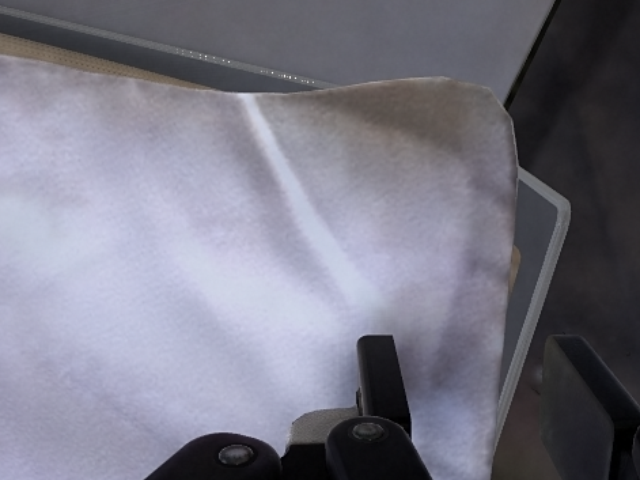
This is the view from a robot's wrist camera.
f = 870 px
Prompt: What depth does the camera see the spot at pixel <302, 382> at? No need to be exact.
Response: Approximately 7 in.

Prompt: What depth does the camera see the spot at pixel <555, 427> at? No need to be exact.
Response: Approximately 6 in.

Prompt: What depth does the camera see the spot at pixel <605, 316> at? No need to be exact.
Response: Approximately 21 in.

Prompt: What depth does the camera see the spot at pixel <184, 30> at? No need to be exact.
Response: Approximately 13 in.

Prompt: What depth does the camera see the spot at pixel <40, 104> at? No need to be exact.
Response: Approximately 6 in.

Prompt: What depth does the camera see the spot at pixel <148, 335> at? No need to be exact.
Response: Approximately 7 in.

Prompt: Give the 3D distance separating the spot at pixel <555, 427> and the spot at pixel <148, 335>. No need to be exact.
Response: Looks like 3 in.

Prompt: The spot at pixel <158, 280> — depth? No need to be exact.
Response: Somewhere near 7 in.

